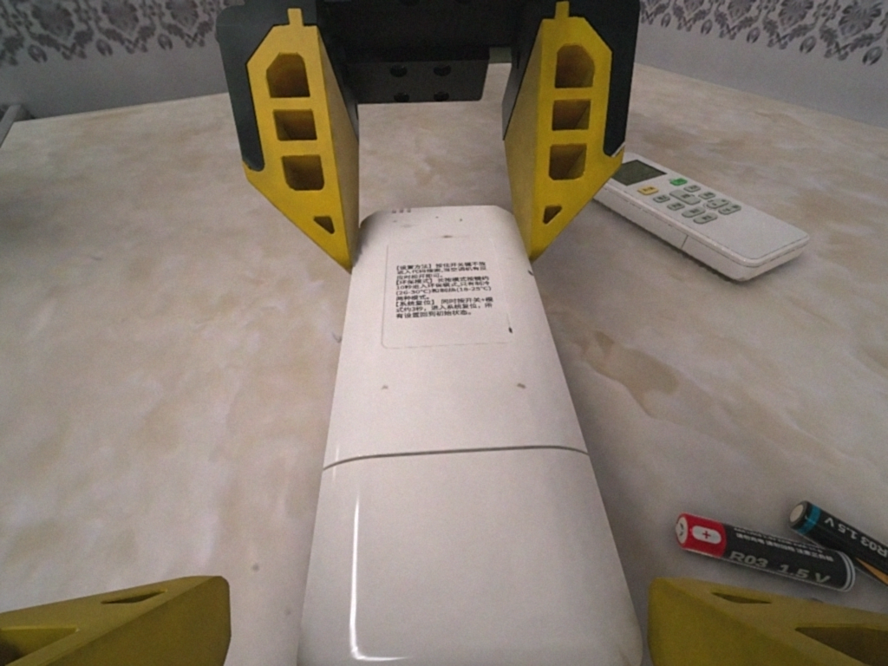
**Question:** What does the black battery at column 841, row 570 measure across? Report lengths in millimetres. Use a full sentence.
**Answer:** A grasp on the black battery at column 841, row 570 requires a jaw opening of about 10 mm.

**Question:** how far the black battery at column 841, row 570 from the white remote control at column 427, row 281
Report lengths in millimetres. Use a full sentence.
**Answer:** distance from the black battery at column 841, row 570 to the white remote control at column 427, row 281 is roughly 136 mm

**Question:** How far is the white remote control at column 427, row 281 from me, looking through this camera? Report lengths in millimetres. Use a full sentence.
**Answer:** From where the picture was taken, the white remote control at column 427, row 281 is about 109 mm away.

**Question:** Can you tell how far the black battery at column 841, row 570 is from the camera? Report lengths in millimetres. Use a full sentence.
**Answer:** The black battery at column 841, row 570 appears at a camera distance of 108 mm.

